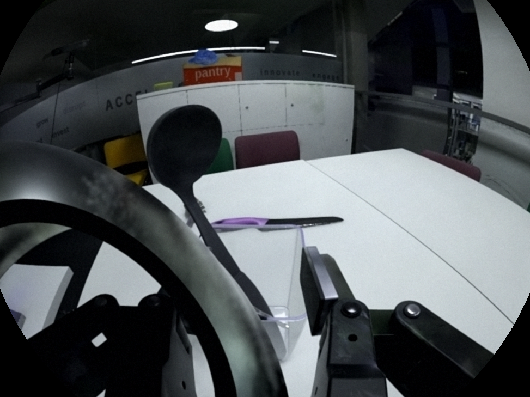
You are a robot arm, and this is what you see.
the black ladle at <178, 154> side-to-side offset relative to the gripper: left: 0.097 metres
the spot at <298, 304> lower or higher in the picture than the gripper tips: lower
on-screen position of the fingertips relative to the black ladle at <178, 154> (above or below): below
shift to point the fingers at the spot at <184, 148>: left: 0.091 metres, then up: 0.052 metres
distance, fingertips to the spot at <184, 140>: 0.176 metres
